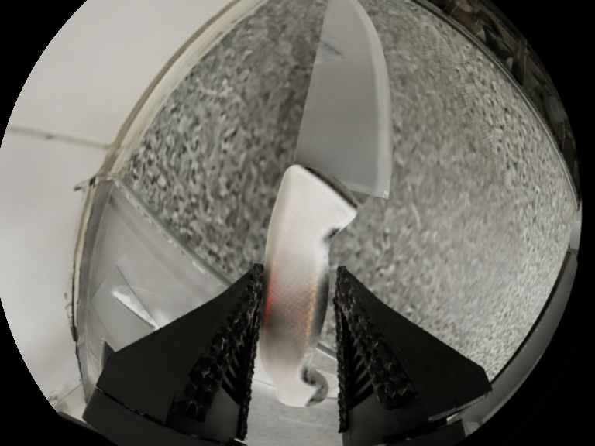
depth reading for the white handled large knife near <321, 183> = 88 mm
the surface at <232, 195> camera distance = 159 mm
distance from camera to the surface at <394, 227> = 151 mm
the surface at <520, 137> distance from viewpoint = 130 mm
